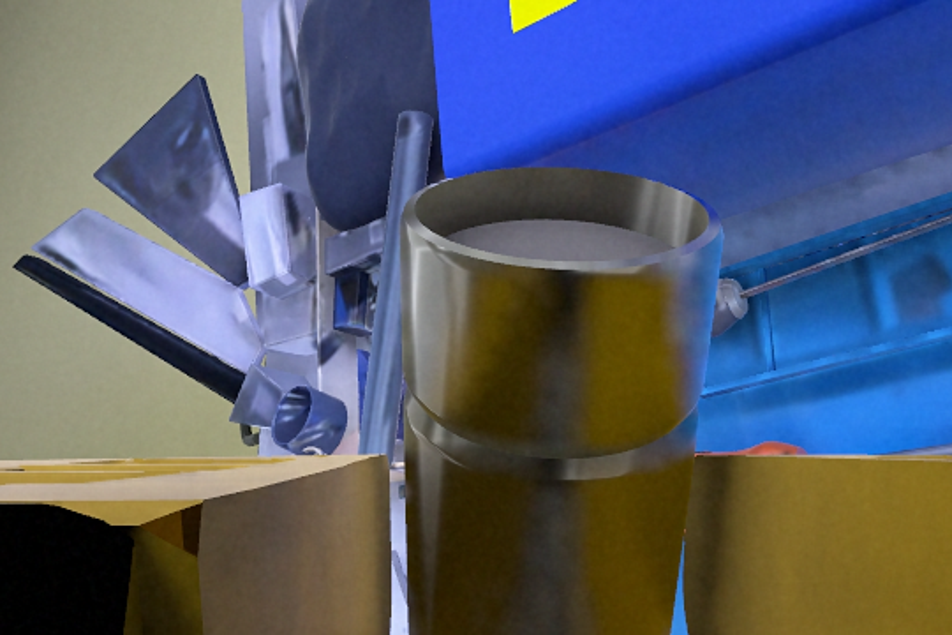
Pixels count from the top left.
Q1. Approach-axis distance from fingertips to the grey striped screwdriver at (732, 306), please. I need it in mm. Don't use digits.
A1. Two hundred forty millimetres.

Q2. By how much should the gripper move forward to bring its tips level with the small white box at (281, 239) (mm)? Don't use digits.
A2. Three hundred eighty-two millimetres.

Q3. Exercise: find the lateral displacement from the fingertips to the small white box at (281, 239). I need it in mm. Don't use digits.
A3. Left ninety-four millimetres.

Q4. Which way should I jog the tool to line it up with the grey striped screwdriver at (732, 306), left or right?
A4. Right.

